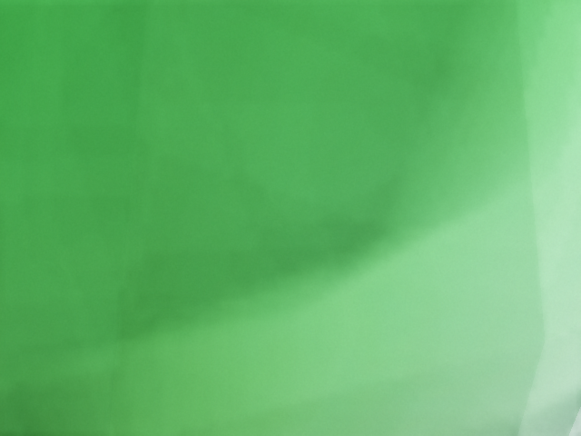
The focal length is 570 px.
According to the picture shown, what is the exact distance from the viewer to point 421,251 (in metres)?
0.034

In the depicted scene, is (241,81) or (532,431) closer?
(241,81)

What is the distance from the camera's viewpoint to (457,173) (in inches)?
1.25

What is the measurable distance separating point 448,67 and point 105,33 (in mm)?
16

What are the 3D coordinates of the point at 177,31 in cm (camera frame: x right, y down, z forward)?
(-0.5, -0.8, 2.4)

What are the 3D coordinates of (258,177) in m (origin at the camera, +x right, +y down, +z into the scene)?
(-0.002, -0.002, 0.029)

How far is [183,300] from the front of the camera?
0.103ft

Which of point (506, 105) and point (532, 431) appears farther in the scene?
point (532, 431)

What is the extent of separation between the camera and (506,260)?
0.119 ft

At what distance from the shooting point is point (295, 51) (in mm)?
26

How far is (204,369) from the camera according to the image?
1.36 inches

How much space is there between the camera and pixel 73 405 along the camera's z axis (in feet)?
0.111

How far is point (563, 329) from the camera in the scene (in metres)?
0.042

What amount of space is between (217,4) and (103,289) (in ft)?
0.051

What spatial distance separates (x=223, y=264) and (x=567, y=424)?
42 mm

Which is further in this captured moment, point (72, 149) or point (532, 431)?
point (532, 431)

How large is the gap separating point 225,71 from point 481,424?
1.48 inches

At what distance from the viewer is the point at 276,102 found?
0.027 m

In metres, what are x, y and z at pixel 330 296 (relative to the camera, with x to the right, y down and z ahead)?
(0.002, 0.005, 0.034)
